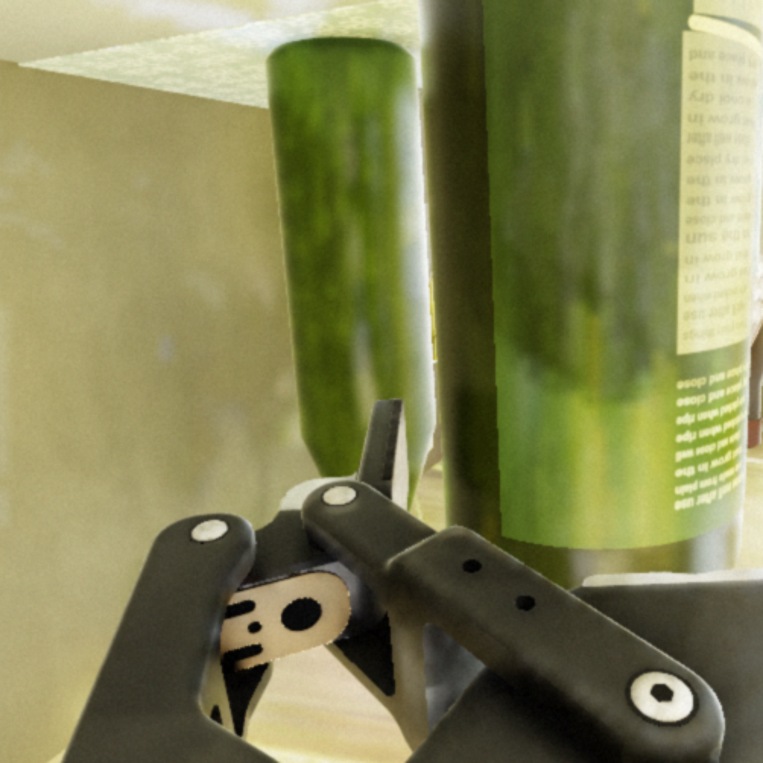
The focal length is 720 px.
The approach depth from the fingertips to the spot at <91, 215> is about 0.164 m.
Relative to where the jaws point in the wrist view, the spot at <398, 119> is 0.053 m up.
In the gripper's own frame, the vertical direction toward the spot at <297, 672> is down.
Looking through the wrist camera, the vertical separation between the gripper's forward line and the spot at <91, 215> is 0.013 m up.
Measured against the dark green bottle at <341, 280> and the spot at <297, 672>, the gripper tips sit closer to the dark green bottle at <341, 280>.
